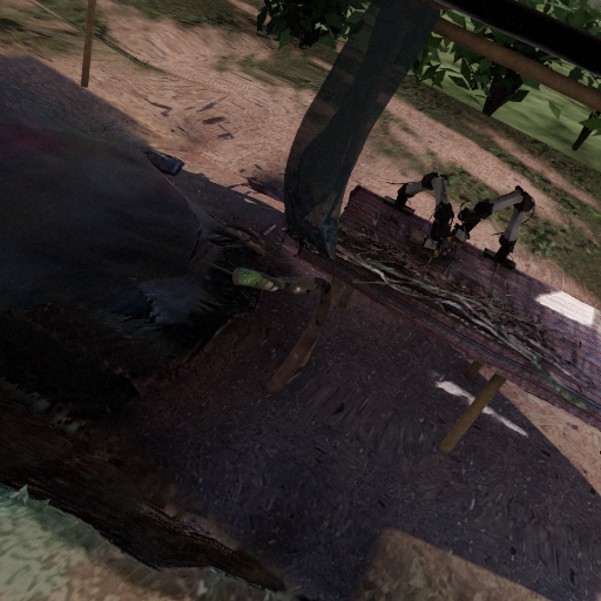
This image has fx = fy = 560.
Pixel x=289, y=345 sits 335 centimetres from the camera.
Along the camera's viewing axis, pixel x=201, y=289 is 348 centimetres out.
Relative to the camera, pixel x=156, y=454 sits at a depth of 260 centimetres.
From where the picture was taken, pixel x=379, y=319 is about 377 centimetres away.
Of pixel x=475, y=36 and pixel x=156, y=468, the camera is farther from pixel x=156, y=468.
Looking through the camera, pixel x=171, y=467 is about 257 centimetres away.
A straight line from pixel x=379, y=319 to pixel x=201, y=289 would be 121 centimetres long.
